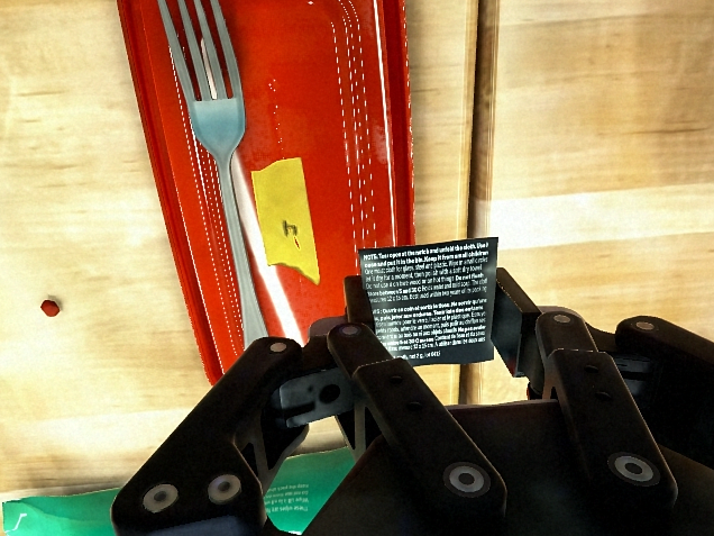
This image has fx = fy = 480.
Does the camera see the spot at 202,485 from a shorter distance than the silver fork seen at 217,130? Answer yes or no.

Yes.

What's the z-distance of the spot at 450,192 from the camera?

242 millimetres.

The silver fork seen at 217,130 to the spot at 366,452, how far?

163 millimetres.

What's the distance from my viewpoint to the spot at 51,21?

203 millimetres.

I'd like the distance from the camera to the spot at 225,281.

236 millimetres.

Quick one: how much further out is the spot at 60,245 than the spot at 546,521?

166 millimetres.

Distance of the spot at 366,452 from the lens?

92 millimetres.

